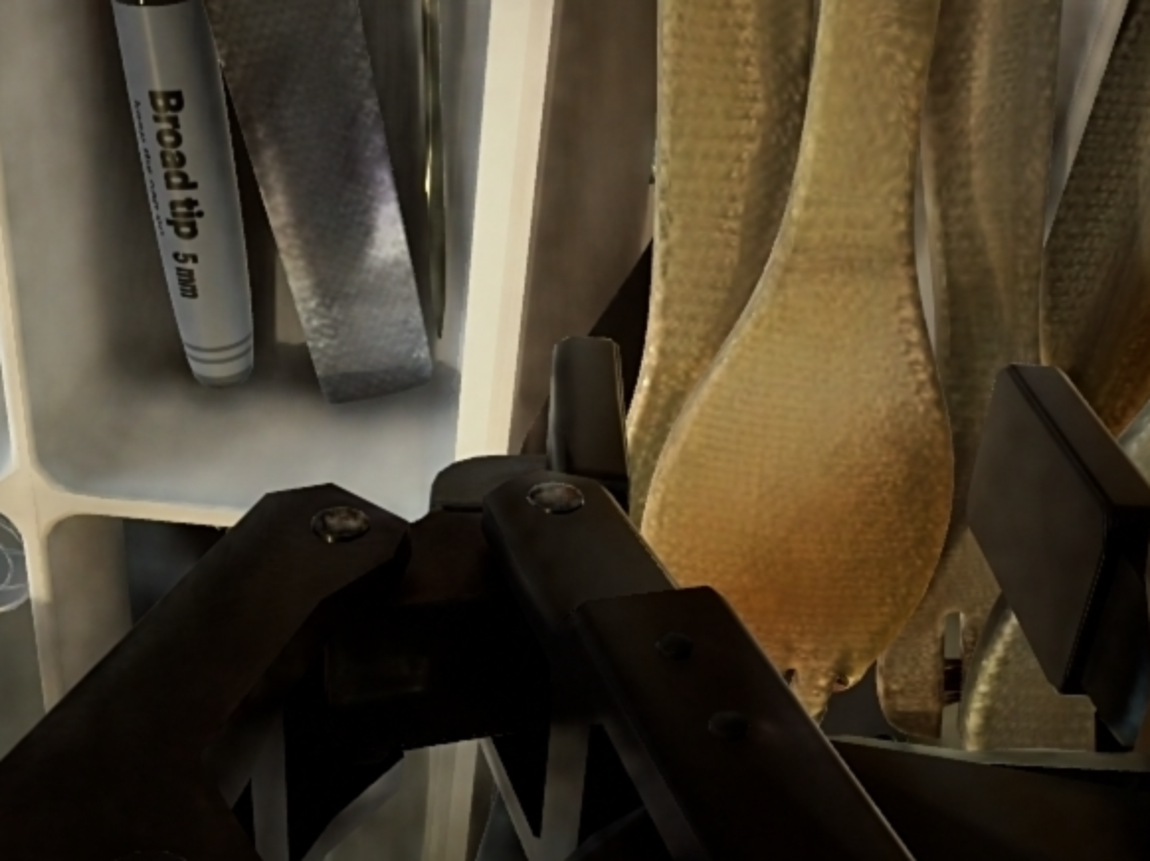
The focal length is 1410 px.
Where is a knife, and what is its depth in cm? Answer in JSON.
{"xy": [287, 82], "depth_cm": 27.1}
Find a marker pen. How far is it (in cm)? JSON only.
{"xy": [157, 52], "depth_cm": 26.9}
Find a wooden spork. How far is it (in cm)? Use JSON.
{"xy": [814, 529], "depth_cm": 26.5}
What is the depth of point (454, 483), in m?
0.136
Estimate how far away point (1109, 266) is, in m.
0.295
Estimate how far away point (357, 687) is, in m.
0.118
